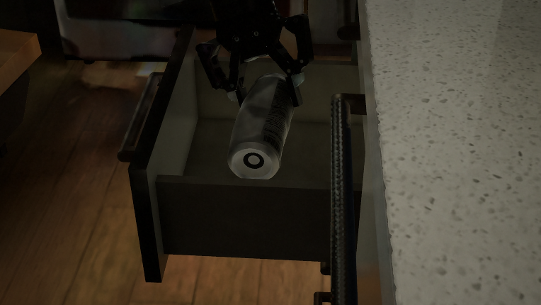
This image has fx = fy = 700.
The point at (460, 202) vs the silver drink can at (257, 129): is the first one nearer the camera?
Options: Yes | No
Yes
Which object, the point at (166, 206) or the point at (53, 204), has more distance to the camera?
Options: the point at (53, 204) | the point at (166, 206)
the point at (53, 204)
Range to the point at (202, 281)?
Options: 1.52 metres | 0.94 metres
1.52 metres
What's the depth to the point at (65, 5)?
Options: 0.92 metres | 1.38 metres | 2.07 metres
2.07 metres
